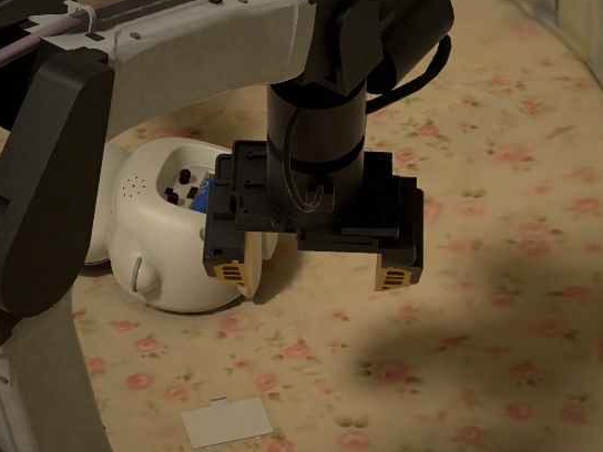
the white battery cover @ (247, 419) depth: 1.60 meters.
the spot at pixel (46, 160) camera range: 1.09 meters.
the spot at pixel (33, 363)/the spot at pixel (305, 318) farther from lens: The spot at pixel (305, 318).
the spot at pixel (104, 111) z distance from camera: 1.11 meters.
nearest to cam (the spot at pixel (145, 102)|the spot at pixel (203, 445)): The spot at pixel (145, 102).
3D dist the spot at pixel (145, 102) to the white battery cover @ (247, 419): 0.48 meters.
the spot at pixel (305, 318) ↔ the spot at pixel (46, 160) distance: 0.62 meters.
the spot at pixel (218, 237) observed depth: 1.43 meters.
